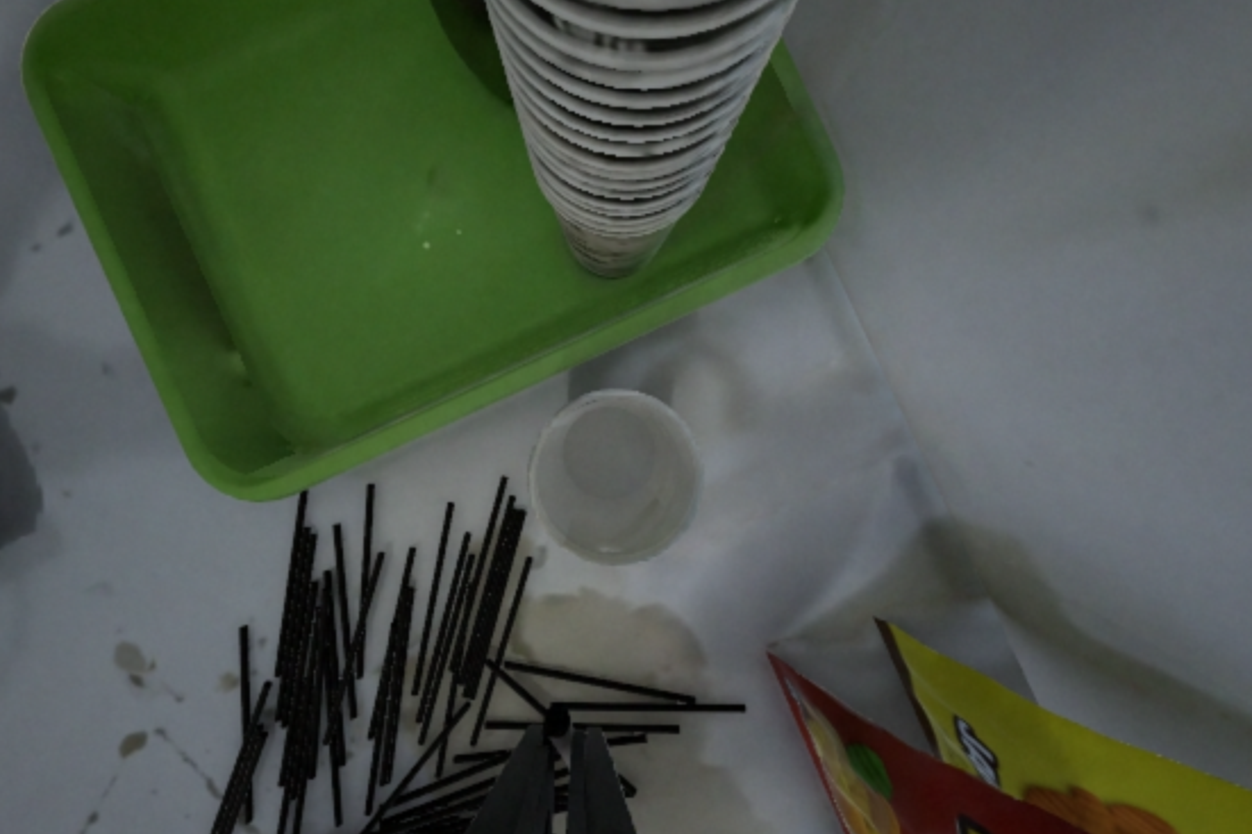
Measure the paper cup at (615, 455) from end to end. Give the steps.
Physical span ~ 7.0 cm
Edges: (615, 388), (615, 565)
Span in the image = 565 - 388 = 177 px
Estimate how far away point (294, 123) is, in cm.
25.5
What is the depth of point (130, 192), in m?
0.236
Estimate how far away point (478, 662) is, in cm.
25.1
